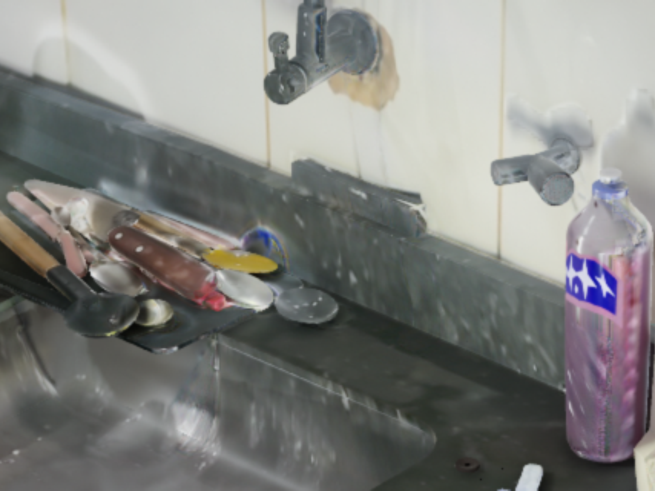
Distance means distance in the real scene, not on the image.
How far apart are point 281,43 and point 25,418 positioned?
1.382ft

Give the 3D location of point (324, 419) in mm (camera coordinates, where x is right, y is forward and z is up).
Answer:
(-2, 2147, -134)

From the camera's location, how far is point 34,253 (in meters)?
2.287

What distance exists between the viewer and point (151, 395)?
7.474 ft

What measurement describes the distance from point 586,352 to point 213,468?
0.385 m

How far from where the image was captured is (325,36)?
6.914 feet

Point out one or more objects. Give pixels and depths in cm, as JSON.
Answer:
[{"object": "pink dish soap bottle", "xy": [615, 361], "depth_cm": 196.4}, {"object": "pink handled utensil", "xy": [80, 270], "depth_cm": 227.4}, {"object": "dark grey tap", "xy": [341, 34], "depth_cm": 214.3}, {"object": "black rectangular block", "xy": [362, 191], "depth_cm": 219.5}, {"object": "wooden handled ladle", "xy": [91, 316], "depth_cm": 220.7}, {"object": "knife", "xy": [148, 249], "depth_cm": 226.8}]

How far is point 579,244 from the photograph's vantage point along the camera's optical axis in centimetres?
193.4

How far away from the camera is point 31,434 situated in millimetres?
2276

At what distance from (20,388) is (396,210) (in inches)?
14.07

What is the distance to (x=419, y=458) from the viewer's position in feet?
6.844

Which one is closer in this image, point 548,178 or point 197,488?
point 548,178

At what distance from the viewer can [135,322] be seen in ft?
7.206

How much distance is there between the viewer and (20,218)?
7.813 feet

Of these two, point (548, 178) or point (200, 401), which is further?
point (200, 401)

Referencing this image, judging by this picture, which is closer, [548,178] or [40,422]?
[548,178]

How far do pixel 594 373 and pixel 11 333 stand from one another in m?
0.539

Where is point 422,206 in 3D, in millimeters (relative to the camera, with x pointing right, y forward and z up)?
(74, 2166, 30)
